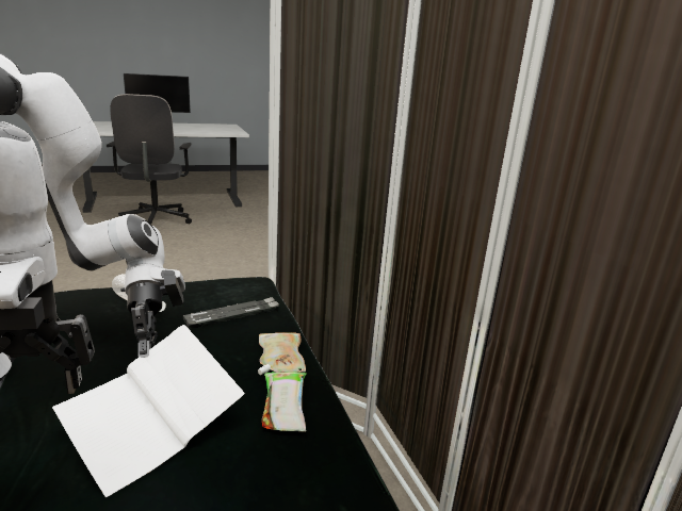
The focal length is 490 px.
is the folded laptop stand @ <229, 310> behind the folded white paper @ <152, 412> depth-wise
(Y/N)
Y
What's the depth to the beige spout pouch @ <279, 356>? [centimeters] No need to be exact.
I'd estimate 123 centimeters.
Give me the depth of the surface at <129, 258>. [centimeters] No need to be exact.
Depth: 113 centimeters.
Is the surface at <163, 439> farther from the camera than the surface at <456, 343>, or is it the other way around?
The surface at <456, 343> is the more distant one.
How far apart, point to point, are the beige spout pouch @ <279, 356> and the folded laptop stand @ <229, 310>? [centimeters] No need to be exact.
Roughly 30 centimeters.
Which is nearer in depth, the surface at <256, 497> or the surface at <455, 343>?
The surface at <256, 497>, by the look of it.
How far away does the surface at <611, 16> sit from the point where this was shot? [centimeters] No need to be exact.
The depth is 89 centimeters.
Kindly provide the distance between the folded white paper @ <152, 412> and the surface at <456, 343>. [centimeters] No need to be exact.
They're about 84 centimeters apart.
